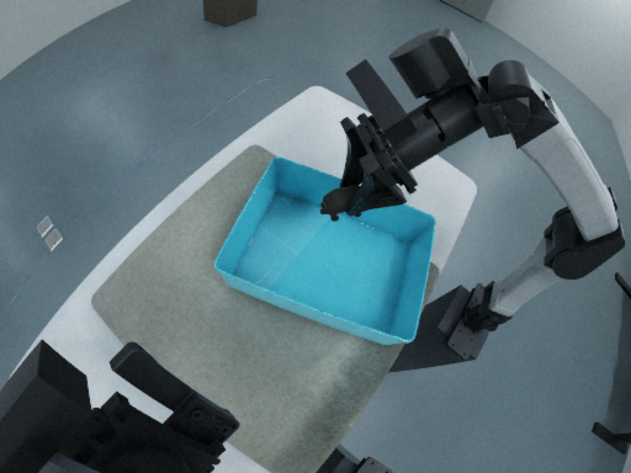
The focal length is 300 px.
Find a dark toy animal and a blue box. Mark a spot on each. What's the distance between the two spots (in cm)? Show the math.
Dark toy animal: at (333, 202), depth ≈ 38.2 cm
Blue box: at (306, 269), depth ≈ 53.9 cm
Offset in the image plane ≈ 10.9 cm
Depth offset = 53.9 - 38.2 = 15.7 cm
Straight-line distance = √(offset in the image plane² + depth offset²) = √(10.9² + 15.7²) = 19.1 cm
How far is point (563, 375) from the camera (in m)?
1.21
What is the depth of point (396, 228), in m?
0.58
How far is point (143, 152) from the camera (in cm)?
148.2
